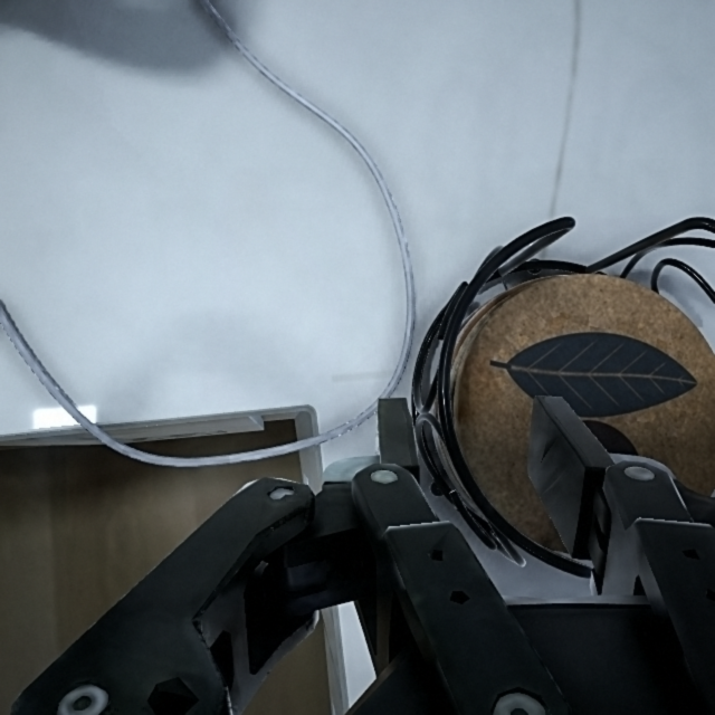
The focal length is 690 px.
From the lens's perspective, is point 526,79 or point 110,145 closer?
point 110,145

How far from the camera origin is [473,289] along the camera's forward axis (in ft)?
0.641

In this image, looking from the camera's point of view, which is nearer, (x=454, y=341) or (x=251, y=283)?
(x=454, y=341)

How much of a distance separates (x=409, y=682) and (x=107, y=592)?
1.152m

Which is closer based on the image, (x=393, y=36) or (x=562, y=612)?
(x=562, y=612)

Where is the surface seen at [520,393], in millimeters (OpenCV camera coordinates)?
(55, 12, 234)

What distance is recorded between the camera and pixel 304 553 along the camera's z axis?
0.116 m

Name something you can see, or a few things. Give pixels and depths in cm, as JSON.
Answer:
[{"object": "black wire coaster holder", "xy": [488, 528], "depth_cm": 25.9}, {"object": "cable", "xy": [411, 312], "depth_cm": 27.3}]

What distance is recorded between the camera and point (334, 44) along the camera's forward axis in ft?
0.948

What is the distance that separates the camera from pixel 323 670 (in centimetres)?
112.5

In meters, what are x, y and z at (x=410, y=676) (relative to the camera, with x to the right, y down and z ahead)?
(0.006, 0.039, 0.083)

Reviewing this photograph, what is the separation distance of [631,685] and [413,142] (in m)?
0.243

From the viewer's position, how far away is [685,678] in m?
0.078

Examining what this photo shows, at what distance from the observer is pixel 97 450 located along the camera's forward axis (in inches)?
44.57

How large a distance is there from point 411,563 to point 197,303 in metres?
0.195

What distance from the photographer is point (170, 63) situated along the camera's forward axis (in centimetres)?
28.0

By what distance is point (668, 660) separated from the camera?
0.280 ft

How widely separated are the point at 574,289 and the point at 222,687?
0.197 m
